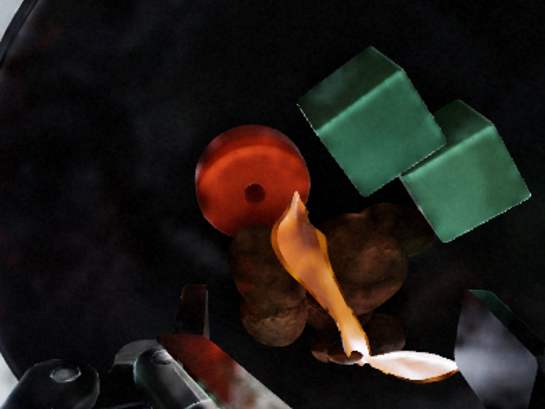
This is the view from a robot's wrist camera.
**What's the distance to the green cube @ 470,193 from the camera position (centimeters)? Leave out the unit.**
17.0

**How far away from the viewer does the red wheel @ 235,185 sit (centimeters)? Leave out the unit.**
17.2

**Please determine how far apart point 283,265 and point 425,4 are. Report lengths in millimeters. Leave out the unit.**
80

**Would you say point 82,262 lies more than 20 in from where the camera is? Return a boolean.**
False

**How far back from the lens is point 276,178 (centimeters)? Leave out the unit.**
17.3

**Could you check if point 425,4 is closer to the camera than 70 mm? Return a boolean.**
False

